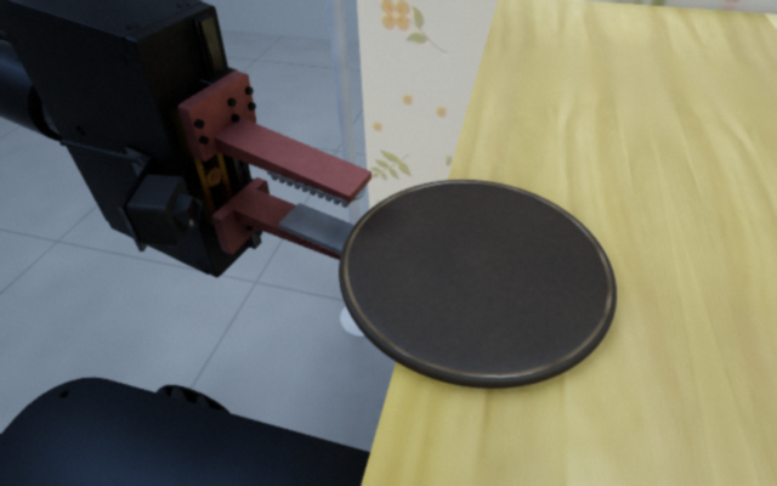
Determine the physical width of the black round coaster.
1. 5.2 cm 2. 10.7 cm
2.
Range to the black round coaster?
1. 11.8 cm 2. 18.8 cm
2.
